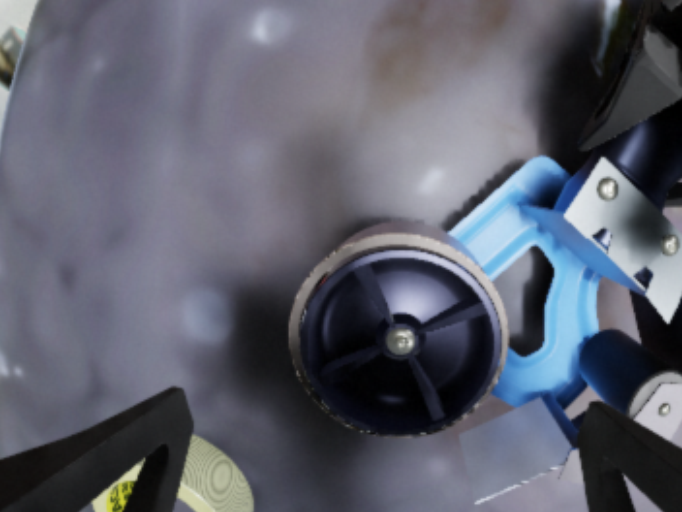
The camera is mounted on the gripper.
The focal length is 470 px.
How far ahead of your fingertips is point (423, 429), counting only the way the gripper faces?
0.049 metres more.
Starting from the current fingertip position, how should the arm move in the gripper frame to reach the tape core at (417, 235)?
The tape core at (417, 235) is 0.010 metres right, 0.017 metres up and 0.075 metres forward.
How far is point (423, 429) laterally from where the fingertips are?
That's 0.013 metres right.
In gripper-forward terms, how far away is point (16, 365) from the tips?
Something like 0.121 metres.
Measure the sideways offset of point (16, 365) from the jaws.
Approximately 0.284 metres left.
End effector frame, image vertical: up or down toward point (423, 429)?
That's a move down.
